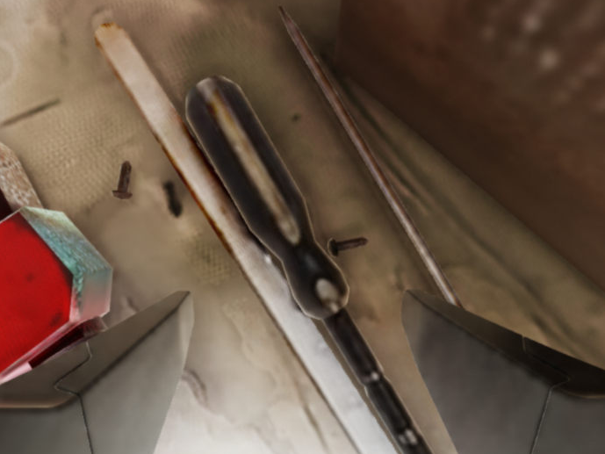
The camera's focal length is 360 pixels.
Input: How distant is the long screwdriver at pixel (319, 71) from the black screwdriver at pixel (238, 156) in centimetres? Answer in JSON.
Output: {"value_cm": 4.5}
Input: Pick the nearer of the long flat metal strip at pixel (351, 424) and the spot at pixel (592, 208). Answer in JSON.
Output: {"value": "spot at pixel (592, 208)"}
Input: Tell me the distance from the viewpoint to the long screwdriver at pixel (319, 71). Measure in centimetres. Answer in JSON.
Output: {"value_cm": 13.0}
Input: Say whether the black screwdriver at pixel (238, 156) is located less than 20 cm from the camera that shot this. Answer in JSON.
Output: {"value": true}
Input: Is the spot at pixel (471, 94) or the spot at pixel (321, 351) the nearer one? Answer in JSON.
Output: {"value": "spot at pixel (471, 94)"}
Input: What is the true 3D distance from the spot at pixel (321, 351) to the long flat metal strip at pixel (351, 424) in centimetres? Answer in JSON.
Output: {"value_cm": 2.8}
